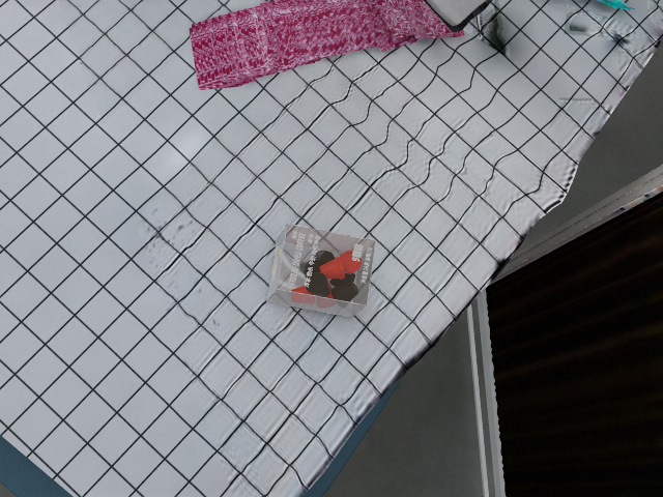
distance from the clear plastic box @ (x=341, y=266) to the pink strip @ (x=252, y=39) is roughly 0.34 m
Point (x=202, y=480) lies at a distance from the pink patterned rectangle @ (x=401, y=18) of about 0.67 m.
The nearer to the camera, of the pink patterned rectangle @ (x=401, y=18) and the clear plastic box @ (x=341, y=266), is the clear plastic box.
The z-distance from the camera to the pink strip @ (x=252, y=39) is 1.30 m.
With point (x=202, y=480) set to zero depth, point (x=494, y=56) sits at 0.22 m.
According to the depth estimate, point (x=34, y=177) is 1.20 m from the camera.
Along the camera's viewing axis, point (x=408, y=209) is 1.30 m out.
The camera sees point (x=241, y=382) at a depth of 1.20 m.
